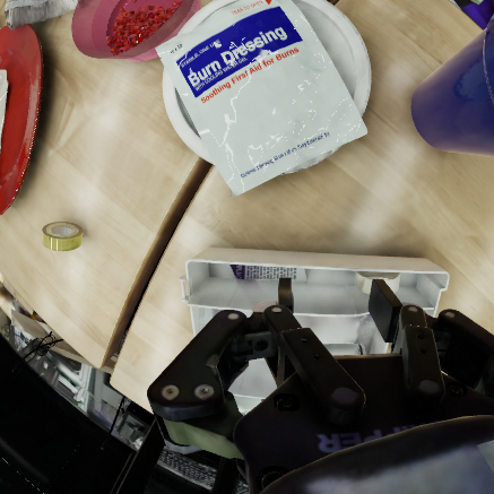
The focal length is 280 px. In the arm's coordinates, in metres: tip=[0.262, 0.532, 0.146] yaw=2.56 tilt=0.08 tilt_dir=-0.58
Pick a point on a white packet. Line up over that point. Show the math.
White packet: pixel (250, 65)
Going straight down, the gripper lands at: (323, 256)
Error right in the picture: about -0.057 m
Error up in the picture: about 0.145 m
Picture right, in the arm's axes = (cos(yaw), sin(yaw)) = (cos(2.56), sin(2.56)) = (-0.836, 0.549)
Picture up, in the arm's axes = (-sin(yaw), cos(yaw)) = (-0.549, -0.836)
Move = error right * picture right + error up * picture up = -0.057 * (-0.836, 0.549) + 0.145 * (-0.549, -0.836) = (-0.032, -0.153) m
Goal = tip + move = (0.262, 0.532) + (-0.032, -0.153) = (0.230, 0.379) m
Distance to move = sqrt((-0.032)^2 + (-0.153)^2) = 0.156 m
Lined up before moving (within 0.02 m)? 0.156 >= 0.02, so no
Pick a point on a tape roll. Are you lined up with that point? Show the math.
Tape roll: pixel (72, 234)
Going straight down, the gripper lands at: (323, 256)
Error right in the picture: about -0.240 m
Error up in the picture: about 0.017 m
Picture right, in the arm's axes = (cos(yaw), sin(yaw)) = (cos(2.56), sin(2.56)) = (-0.836, 0.549)
Picture up, in the arm's axes = (-sin(yaw), cos(yaw)) = (-0.549, -0.836)
Move = error right * picture right + error up * picture up = -0.240 * (-0.836, 0.549) + 0.017 * (-0.549, -0.836) = (0.191, -0.146) m
Goal = tip + move = (0.262, 0.532) + (0.191, -0.146) = (0.453, 0.386) m
Distance to move = sqrt(0.191^2 + (-0.146)^2) = 0.240 m
Lined up (within 0.02 m)? 0.240 >= 0.02, so no
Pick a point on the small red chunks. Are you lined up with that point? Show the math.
Small red chunks: pixel (126, 16)
Going straight down, the gripper lands at: (323, 256)
Error right in the picture: about -0.185 m
Error up in the picture: about 0.228 m
Picture right, in the arm's axes = (cos(yaw), sin(yaw)) = (cos(2.56), sin(2.56)) = (-0.836, 0.549)
Picture up, in the arm's axes = (-sin(yaw), cos(yaw)) = (-0.549, -0.836)
Move = error right * picture right + error up * picture up = -0.185 * (-0.836, 0.549) + 0.228 * (-0.549, -0.836) = (0.029, -0.292) m
Goal = tip + move = (0.262, 0.532) + (0.029, -0.292) = (0.291, 0.240) m
Distance to move = sqrt(0.029^2 + (-0.292)^2) = 0.293 m
Lined up (within 0.02 m)? 0.293 >= 0.02, so no
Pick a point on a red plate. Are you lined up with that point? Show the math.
Red plate: pixel (17, 146)
Going straight down, the gripper lands at: (323, 256)
Error right in the picture: about -0.358 m
Error up in the picture: about 0.121 m
Picture right, in the arm's axes = (cos(yaw), sin(yaw)) = (cos(2.56), sin(2.56)) = (-0.836, 0.549)
Picture up, in the arm's axes = (-sin(yaw), cos(yaw)) = (-0.549, -0.836)
Move = error right * picture right + error up * picture up = -0.358 * (-0.836, 0.549) + 0.121 * (-0.549, -0.836) = (0.233, -0.298) m
Goal = tip + move = (0.262, 0.532) + (0.233, -0.298) = (0.495, 0.234) m
Distance to move = sqrt(0.233^2 + (-0.298)^2) = 0.378 m
Lined up (within 0.02 m)? 0.378 >= 0.02, so no
